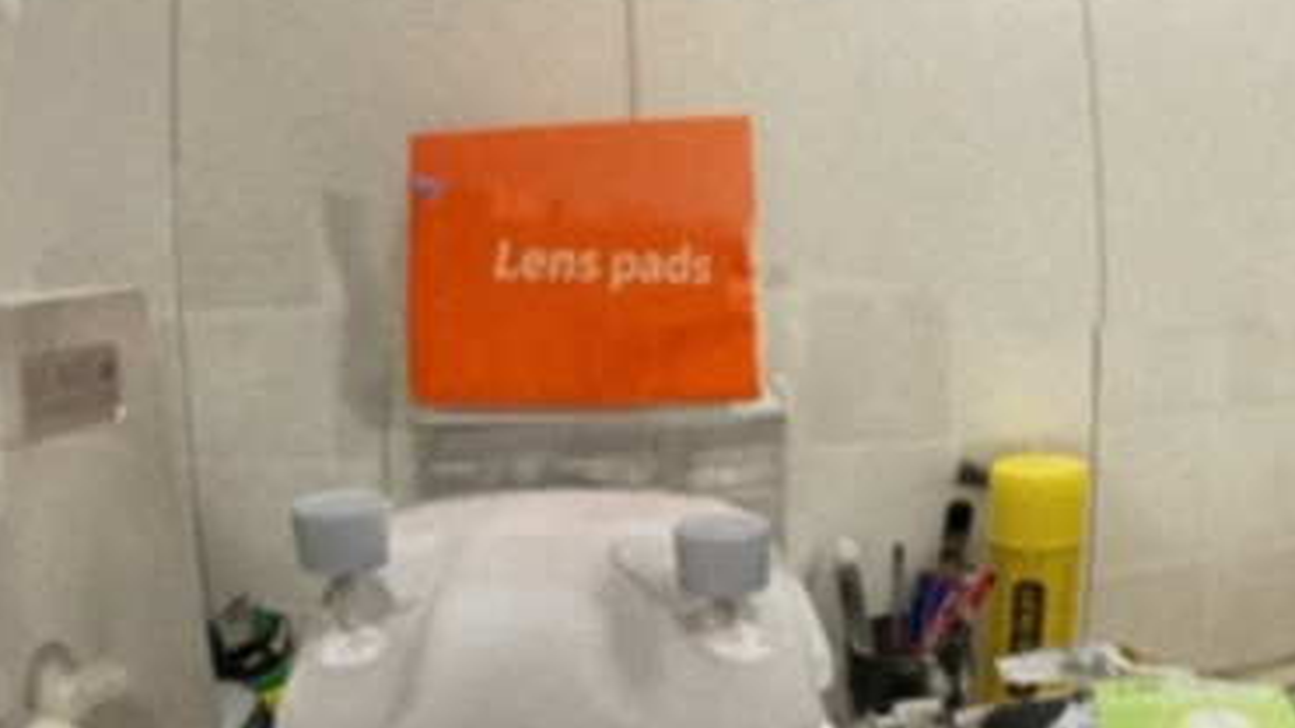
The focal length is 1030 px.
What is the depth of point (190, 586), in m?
0.418
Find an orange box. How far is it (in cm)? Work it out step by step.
Position in the image: (596, 229)
Edge pixels: (406, 260), (759, 260)
Apparent size = 759 - 406 = 353 px
True size ≈ 19.1 cm
Depth = focal length × true size / apparent size = 1030 × 19.1 / 353 = 55.7 cm
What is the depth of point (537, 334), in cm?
54.1
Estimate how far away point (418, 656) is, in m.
0.264
